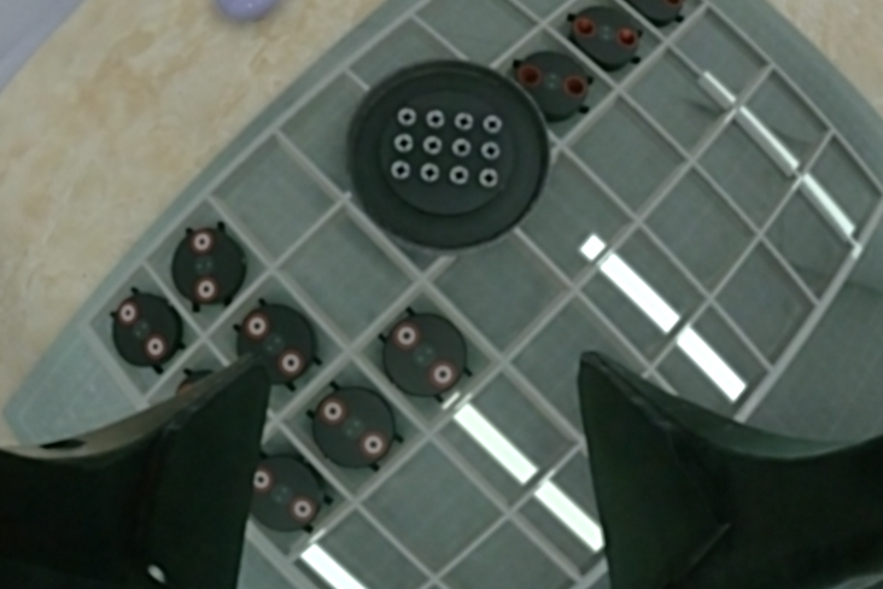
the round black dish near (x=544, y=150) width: 11 centimeters
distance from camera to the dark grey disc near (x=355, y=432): 29 centimeters
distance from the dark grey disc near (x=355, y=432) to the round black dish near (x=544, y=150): 18 centimeters
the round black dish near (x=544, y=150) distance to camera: 30 centimeters
